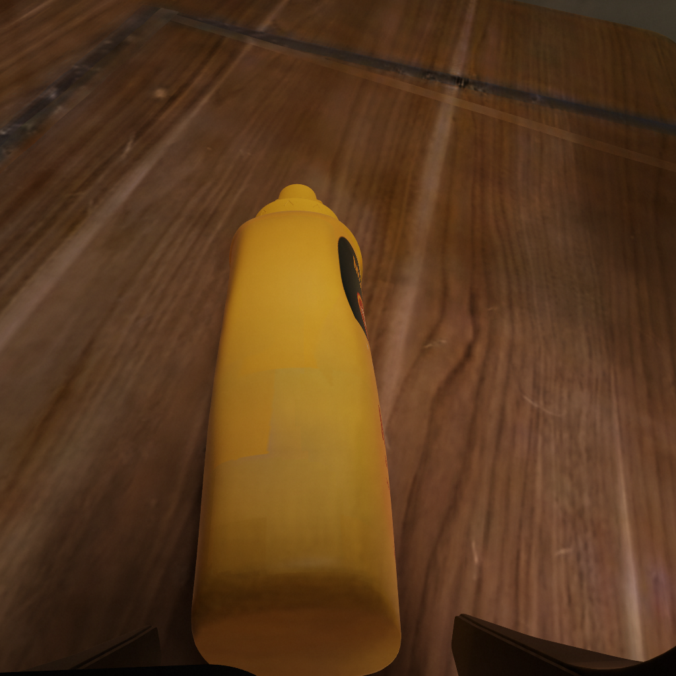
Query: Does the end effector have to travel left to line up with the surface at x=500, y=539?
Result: No.
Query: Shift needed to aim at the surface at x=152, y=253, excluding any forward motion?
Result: Left by 3 inches, then up by 2 inches.
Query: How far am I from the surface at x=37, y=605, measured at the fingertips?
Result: Roughly 4 inches.
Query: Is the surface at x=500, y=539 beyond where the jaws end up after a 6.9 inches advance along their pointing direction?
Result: No.
